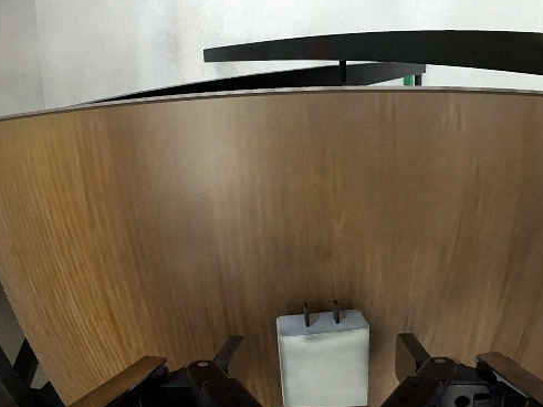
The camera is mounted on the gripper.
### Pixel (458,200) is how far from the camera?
14.2 centimetres.

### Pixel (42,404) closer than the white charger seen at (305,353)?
No.

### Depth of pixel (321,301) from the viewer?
16.8 centimetres.

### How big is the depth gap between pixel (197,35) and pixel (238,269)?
62.8 centimetres.

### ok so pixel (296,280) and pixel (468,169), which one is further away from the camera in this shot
Pixel (296,280).

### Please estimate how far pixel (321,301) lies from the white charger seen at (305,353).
2.8 centimetres.

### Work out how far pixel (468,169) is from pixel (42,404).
41.1 centimetres.

